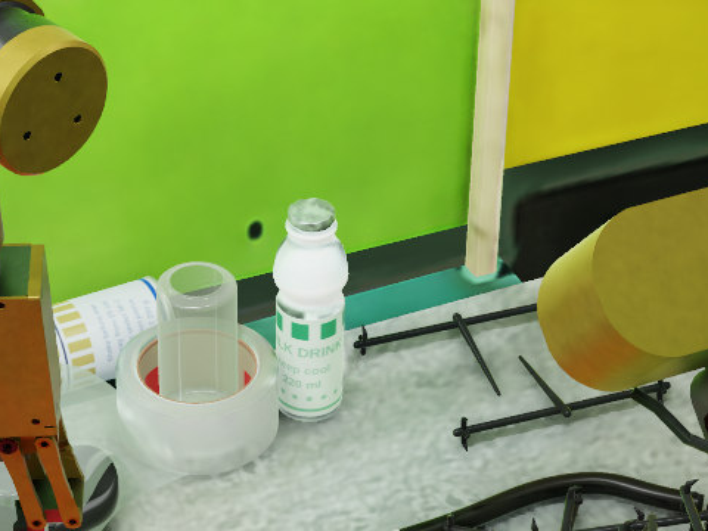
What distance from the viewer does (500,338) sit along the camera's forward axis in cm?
171.1

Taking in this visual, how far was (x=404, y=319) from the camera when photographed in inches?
67.98

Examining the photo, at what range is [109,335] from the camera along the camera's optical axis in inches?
65.13

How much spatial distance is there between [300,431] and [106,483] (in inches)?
6.10

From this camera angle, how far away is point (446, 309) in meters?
1.74

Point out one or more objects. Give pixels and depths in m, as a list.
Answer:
- black plastic sprue (567,409): 1.627 m
- white bottle (311,341): 1.590 m
- black bent tube (540,486): 1.566 m

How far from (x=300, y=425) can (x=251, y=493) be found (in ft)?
0.24

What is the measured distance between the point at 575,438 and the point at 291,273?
0.23 m

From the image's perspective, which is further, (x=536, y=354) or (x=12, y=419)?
(x=536, y=354)

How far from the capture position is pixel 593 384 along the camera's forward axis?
2.249 feet

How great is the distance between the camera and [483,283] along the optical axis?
1.79m

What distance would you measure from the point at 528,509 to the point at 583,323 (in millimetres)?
917

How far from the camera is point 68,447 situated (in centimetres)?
127.7

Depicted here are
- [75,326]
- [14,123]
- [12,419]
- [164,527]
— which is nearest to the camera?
[14,123]

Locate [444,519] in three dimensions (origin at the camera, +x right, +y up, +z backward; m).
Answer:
(0.057, -0.159, -1.538)

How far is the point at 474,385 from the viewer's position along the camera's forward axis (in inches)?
65.71

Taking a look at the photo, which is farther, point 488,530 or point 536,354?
point 536,354

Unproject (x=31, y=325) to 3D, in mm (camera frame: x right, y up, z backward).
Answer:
(-154, -28, -1173)
